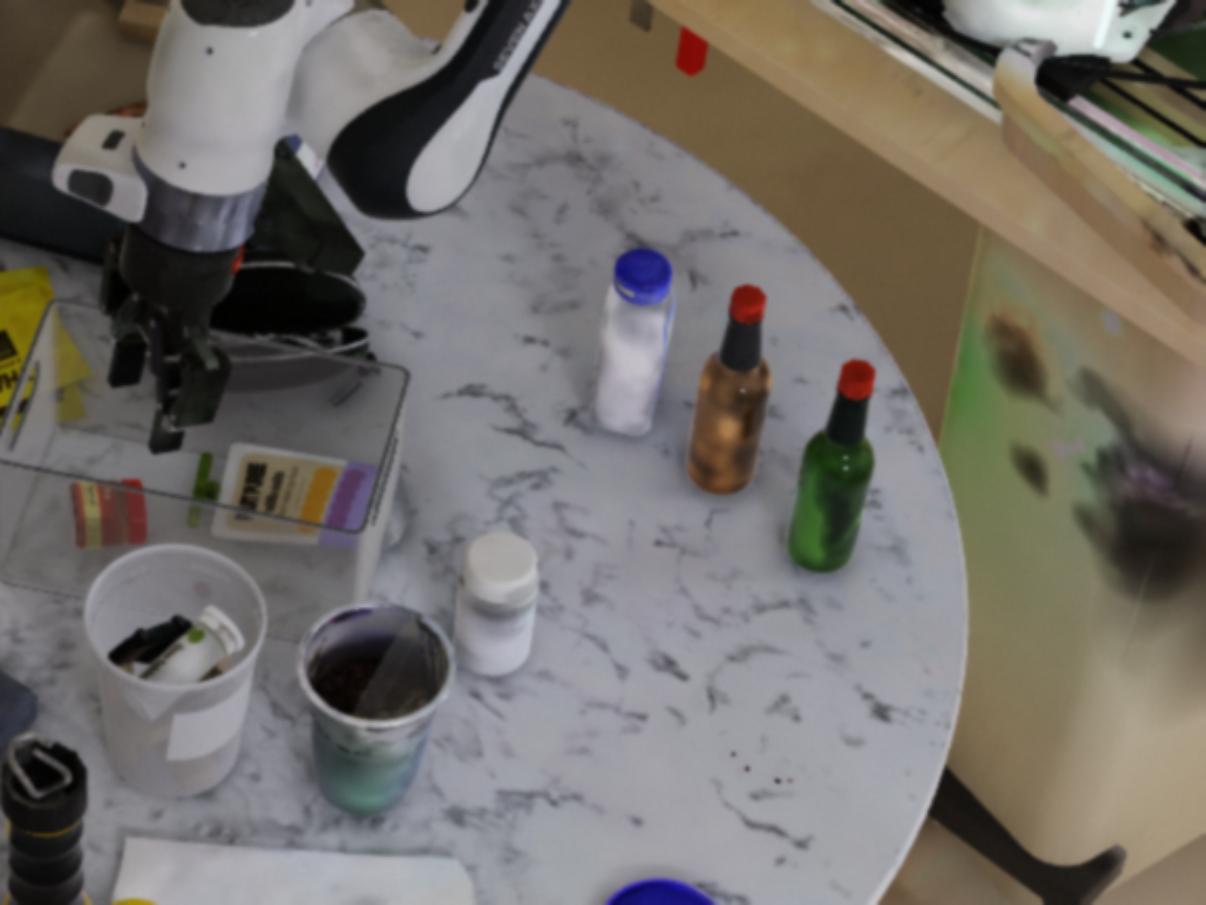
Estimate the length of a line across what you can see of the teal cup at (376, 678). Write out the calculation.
Real size: about 14.3 cm
Opposite edges: (376, 601), (376, 814)
Size in the image = 814 - 601 = 213 px
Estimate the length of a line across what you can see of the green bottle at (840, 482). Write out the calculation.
Real size: about 4.7 cm
Opposite edges: (799, 474), (868, 489)
Size in the image = sqrt((868 - 799)^2 + (489 - 474)^2) = 71 px
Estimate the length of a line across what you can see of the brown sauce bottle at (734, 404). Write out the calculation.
Real size: about 5.0 cm
Opposite edges: (695, 397), (767, 411)
Size in the image = sqrt((767 - 695)^2 + (411 - 397)^2) = 73 px
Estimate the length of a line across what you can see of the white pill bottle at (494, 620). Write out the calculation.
Real size: about 5.1 cm
Opposite edges: (456, 616), (533, 625)
Size in the image = sqrt((533 - 456)^2 + (625 - 616)^2) = 78 px
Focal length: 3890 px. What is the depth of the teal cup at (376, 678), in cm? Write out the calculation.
Depth = focal length * real size / size in the image = 3890 * 14.3 / 213 = 261.2 cm
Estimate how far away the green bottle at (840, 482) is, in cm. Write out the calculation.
Depth = focal length * real size / size in the image = 3890 * 4.7 / 71 = 257.5 cm
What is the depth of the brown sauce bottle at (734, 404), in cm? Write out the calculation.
Depth = focal length * real size / size in the image = 3890 * 5.0 / 73 = 266.4 cm
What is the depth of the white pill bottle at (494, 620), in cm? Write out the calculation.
Depth = focal length * real size / size in the image = 3890 * 5.1 / 78 = 254.3 cm
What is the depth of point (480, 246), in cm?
286.7
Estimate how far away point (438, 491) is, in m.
2.709
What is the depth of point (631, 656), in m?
2.623
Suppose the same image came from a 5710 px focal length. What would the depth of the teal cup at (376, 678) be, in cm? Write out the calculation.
Depth = focal length * real size / size in the image = 5710 * 14.3 / 213 = 383.3 cm
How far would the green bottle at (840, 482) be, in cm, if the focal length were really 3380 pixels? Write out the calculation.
Depth = focal length * real size / size in the image = 3380 * 4.7 / 71 = 223.7 cm
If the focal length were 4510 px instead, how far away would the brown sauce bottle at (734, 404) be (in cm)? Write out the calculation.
Depth = focal length * real size / size in the image = 4510 * 5.0 / 73 = 308.9 cm
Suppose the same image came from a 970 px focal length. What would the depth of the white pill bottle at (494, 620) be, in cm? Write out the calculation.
Depth = focal length * real size / size in the image = 970 * 5.1 / 78 = 63.4 cm
